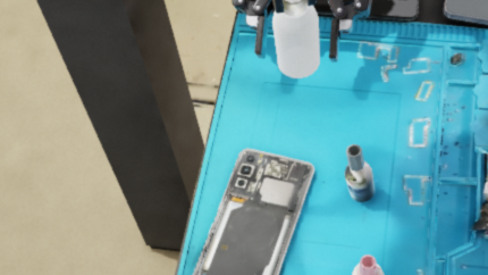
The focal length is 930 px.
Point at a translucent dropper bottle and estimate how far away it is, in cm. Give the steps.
Pixel: (288, 42)
Endpoints: (275, 45), (318, 40)
Apparent size = sqrt((318 - 275)^2 + (45 - 40)^2) = 43 px
Actual size: about 3.5 cm
Depth = focal length * actual size / apparent size = 930 * 3.5 / 43 = 75.7 cm
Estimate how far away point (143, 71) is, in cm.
122.4
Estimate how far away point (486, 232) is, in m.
0.808
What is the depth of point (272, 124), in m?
0.901
